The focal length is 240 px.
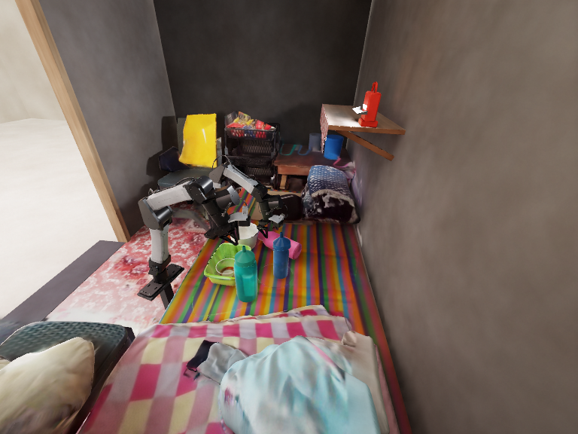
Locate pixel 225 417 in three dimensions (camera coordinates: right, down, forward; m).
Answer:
(-0.161, 0.508, 0.597)

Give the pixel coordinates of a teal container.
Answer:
(244, 275)

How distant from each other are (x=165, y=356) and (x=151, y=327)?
6.05 inches

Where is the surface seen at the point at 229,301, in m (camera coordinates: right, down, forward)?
(-0.266, 0.377, 1.060)

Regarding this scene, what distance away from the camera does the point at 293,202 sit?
1.67m

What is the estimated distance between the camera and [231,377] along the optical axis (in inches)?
25.21

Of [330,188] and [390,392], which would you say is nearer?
[390,392]

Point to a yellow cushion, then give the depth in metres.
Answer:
[196,131], 1.931 metres

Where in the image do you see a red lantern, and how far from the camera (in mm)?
(367, 118), 983 mm

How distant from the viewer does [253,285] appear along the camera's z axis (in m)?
1.01

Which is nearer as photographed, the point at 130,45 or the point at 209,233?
the point at 209,233

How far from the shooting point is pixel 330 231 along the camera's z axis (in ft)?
5.10

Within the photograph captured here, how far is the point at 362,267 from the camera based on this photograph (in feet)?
4.27

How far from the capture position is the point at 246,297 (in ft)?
3.39

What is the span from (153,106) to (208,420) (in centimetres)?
230.2

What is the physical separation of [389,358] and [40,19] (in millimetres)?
2191

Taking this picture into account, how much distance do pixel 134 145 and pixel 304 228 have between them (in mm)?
1515

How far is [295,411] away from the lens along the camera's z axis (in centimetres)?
54.1

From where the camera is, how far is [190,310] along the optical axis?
1.01 metres

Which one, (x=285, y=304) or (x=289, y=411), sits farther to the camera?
(x=285, y=304)

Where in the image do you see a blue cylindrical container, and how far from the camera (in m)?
(332, 144), 1.994 m
